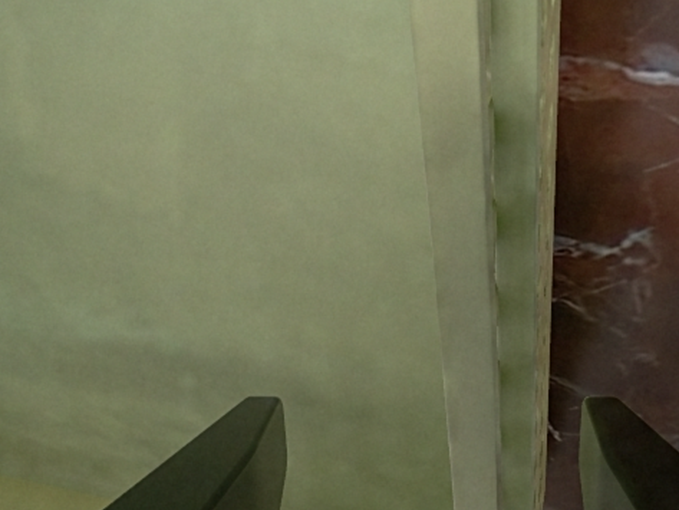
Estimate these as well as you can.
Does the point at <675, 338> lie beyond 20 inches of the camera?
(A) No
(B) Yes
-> (A)
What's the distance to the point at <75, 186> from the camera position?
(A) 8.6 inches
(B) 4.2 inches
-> (A)
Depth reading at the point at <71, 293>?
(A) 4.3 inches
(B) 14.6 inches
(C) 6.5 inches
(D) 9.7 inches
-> (D)
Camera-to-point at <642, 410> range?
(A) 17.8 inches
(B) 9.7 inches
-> (B)
